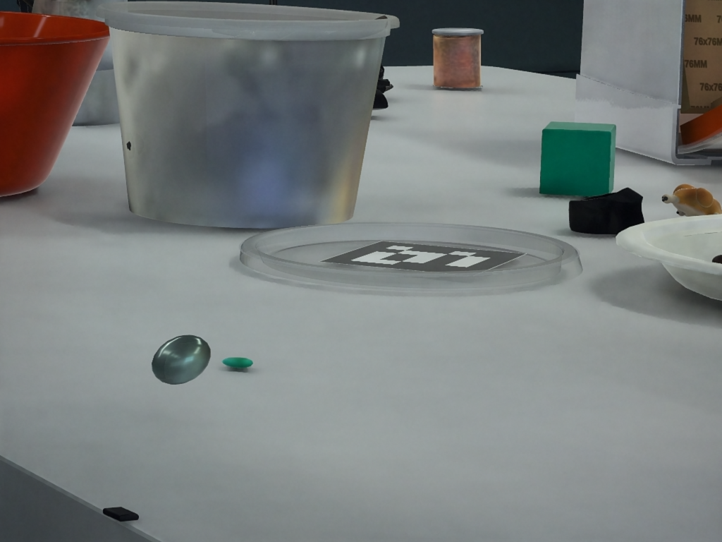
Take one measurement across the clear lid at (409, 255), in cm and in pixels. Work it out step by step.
True size ≈ 11.4 cm
Edges: (240, 253), (580, 259)
Size in the image = √((580 - 240)² + (259 - 253)²) = 340 px
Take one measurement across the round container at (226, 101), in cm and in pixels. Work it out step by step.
True size ≈ 9.4 cm
Edges: (118, 109), (370, 121)
Size in the image = √((370 - 118)² + (121 - 109)²) = 252 px
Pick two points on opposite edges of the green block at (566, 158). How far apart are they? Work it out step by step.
True size ≈ 3.3 cm
Edges: (540, 157), (614, 160)
Size in the image = √((614 - 540)² + (160 - 157)²) = 74 px
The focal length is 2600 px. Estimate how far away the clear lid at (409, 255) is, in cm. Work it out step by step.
Distance from the camera = focal length · true size / size in the image = 2600 · 11.4 / 340 = 87.2 cm
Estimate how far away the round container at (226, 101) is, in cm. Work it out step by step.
Distance from the camera = focal length · true size / size in the image = 2600 · 9.4 / 252 = 97.0 cm
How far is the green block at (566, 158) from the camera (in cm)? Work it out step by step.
Distance from the camera = focal length · true size / size in the image = 2600 · 3.3 / 74 = 115.9 cm
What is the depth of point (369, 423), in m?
0.648
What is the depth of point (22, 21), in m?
1.119
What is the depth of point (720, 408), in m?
0.678
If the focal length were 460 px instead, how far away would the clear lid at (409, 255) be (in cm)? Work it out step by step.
Distance from the camera = focal length · true size / size in the image = 460 · 11.4 / 340 = 15.4 cm
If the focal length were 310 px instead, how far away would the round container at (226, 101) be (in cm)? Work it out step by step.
Distance from the camera = focal length · true size / size in the image = 310 · 9.4 / 252 = 11.6 cm
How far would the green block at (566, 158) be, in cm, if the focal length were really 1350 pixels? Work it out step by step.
Distance from the camera = focal length · true size / size in the image = 1350 · 3.3 / 74 = 60.2 cm
